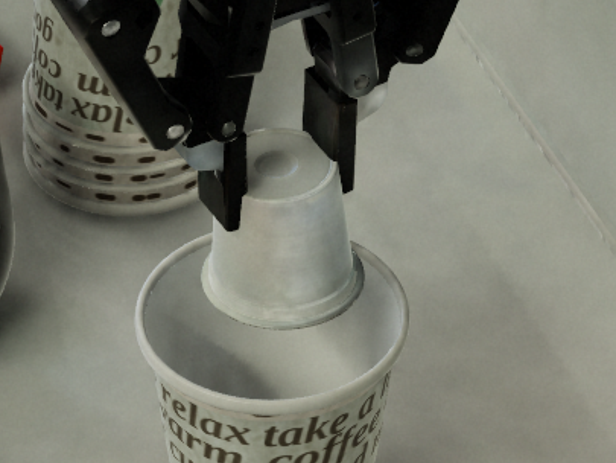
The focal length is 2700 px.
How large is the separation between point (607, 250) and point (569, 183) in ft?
0.141

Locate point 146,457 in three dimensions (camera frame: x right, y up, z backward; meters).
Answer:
(-0.059, -0.083, -0.990)

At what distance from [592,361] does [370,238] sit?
0.110m

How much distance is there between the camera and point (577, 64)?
109.0 cm

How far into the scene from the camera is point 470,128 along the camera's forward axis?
114.0cm

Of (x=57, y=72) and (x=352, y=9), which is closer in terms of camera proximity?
(x=352, y=9)

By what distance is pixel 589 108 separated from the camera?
1.088 metres

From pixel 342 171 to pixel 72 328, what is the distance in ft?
0.784

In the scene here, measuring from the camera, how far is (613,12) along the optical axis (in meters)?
1.043

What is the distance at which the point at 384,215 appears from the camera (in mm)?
1096

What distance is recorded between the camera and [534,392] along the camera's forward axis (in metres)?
1.018

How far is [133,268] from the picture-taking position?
107.0 cm

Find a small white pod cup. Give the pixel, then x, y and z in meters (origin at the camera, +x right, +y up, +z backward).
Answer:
(273, 255), at (-0.011, -0.007, -0.827)

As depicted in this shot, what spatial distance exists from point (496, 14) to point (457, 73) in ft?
0.101

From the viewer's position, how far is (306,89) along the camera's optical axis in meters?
0.834

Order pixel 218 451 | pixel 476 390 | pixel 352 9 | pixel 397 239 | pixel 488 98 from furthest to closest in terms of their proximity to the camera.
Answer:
1. pixel 488 98
2. pixel 397 239
3. pixel 476 390
4. pixel 218 451
5. pixel 352 9

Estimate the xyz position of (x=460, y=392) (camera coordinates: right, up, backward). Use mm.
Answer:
(57, -60, -1017)

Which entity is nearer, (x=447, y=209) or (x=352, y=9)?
(x=352, y=9)
